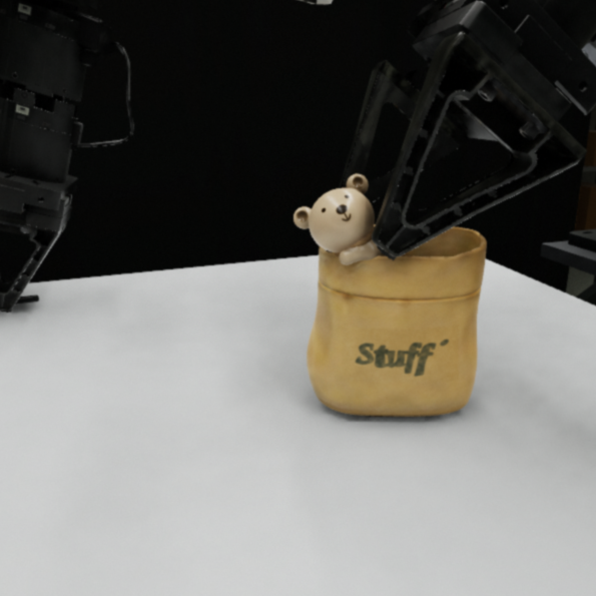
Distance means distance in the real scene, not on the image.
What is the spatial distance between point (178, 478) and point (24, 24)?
0.970 ft

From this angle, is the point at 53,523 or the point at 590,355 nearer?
the point at 53,523

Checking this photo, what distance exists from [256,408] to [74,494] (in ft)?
0.287

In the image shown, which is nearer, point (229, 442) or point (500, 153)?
point (229, 442)

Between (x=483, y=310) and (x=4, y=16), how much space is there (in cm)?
35.8

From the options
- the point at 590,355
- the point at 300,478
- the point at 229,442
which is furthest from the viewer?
the point at 590,355

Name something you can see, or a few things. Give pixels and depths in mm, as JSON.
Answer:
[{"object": "tan round pot", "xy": [407, 311], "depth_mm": 226}]

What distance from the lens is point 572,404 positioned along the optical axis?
0.836ft

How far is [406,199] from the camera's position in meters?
0.207

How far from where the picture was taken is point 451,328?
0.230 meters

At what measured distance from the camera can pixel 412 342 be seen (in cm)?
22.9

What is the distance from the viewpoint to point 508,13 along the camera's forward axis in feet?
0.630

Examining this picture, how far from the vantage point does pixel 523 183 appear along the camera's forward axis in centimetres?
20.2

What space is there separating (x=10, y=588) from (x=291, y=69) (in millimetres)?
1814

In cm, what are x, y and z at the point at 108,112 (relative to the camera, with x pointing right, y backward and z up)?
(-55.1, -165.0, 54.0)

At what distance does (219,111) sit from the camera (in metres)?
1.777

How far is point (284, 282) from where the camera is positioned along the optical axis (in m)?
0.458

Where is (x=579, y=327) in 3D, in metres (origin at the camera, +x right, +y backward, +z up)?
(0.180, -0.344, -0.019)
